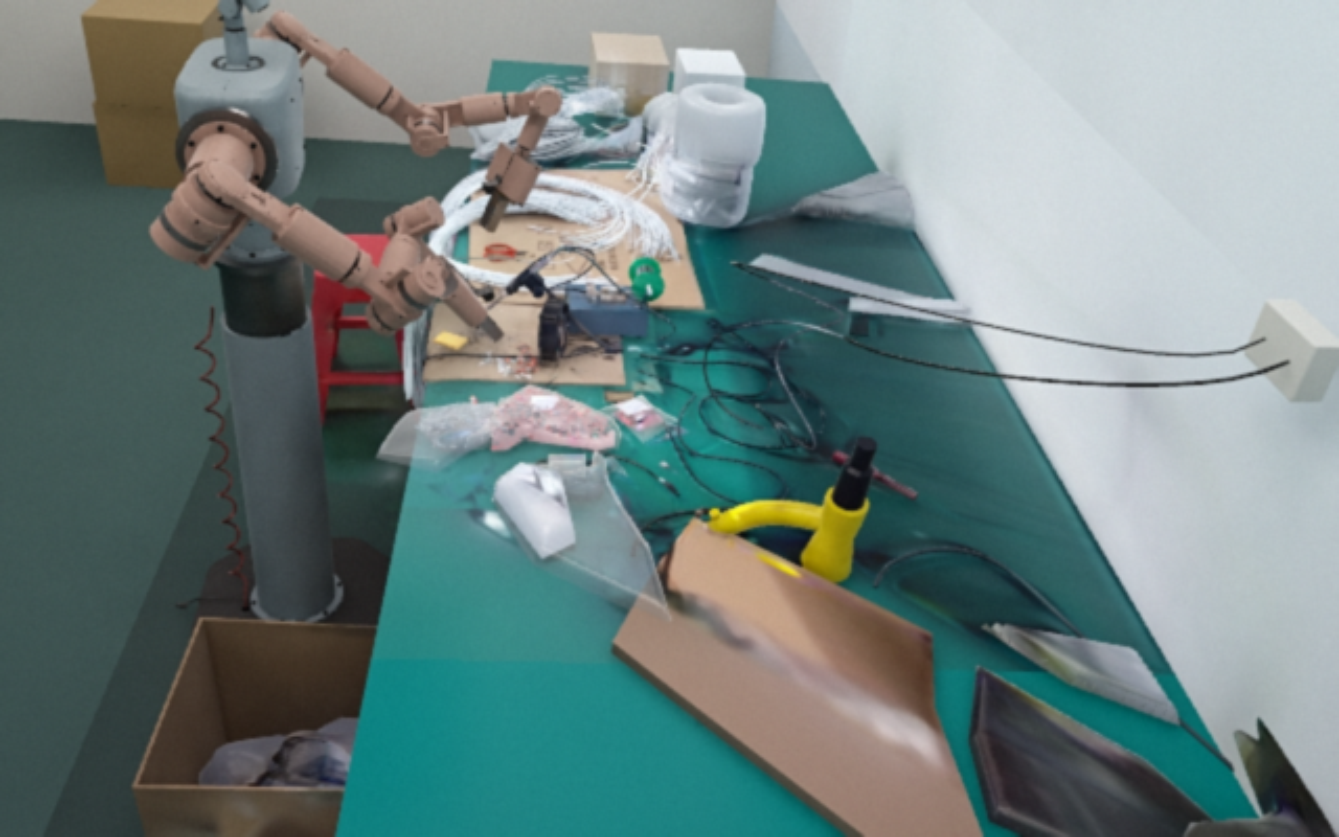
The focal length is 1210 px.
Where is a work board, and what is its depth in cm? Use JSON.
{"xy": [580, 367], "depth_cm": 251.0}
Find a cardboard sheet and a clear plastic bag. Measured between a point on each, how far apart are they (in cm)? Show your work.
Cardboard sheet: pixel (758, 635), depth ≈ 188.0 cm
Clear plastic bag: pixel (570, 547), depth ≈ 198.0 cm
Offset across the image ≈ 32.6 cm
Depth offset = 198.0 - 188.0 = 10.0 cm
Distance = sqrt(offset across the image^2 + depth offset^2) = sqrt(32.6^2 + 10.0^2) = 34.1 cm
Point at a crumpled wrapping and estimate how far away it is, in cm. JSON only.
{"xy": [1088, 672], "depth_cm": 187.5}
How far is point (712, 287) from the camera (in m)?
2.87
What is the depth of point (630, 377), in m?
2.51
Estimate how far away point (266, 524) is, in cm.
264.0
